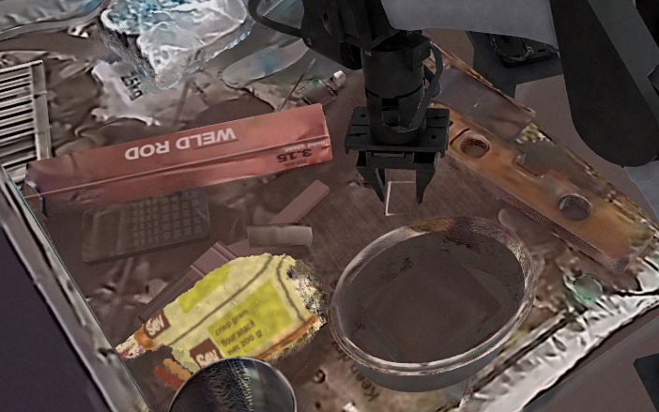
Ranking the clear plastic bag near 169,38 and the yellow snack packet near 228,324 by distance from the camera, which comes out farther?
The clear plastic bag.
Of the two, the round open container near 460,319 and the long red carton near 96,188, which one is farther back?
The long red carton.
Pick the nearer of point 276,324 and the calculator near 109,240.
Point 276,324.
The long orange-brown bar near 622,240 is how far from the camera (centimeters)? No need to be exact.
74 cm.
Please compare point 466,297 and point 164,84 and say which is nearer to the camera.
Point 466,297.
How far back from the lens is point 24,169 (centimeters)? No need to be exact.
90 cm.
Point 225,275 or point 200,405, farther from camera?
Point 225,275.
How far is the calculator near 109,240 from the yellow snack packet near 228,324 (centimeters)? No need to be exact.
21 cm.
